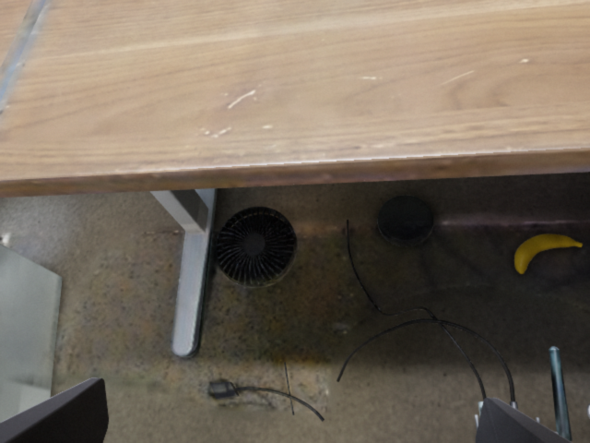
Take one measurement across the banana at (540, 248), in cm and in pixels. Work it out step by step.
Actual span ≈ 13.5 cm
Opposite edges: (514, 261), (567, 237)
Span in pixels = sqrt((567 - 514)^2 + (261 - 237)^2) = 58 px
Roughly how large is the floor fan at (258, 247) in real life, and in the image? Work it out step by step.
Actual span ≈ 21.2 cm
Opposite edges: (215, 247), (297, 247)
Span in pixels = 297 - 215 = 82 px
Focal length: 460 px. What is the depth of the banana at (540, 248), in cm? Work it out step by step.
Depth = focal length * actual span / span in pixels = 460 * 13.5 / 58 = 107.1 cm
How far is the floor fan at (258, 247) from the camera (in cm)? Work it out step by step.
Depth = focal length * actual span / span in pixels = 460 * 21.2 / 82 = 118.9 cm
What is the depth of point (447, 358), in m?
1.024
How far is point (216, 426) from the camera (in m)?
1.047
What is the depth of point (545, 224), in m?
1.119
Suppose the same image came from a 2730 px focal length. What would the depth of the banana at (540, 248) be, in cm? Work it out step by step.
Depth = focal length * actual span / span in pixels = 2730 * 13.5 / 58 = 635.4 cm
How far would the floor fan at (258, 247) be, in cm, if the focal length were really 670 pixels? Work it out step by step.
Depth = focal length * actual span / span in pixels = 670 * 21.2 / 82 = 173.2 cm
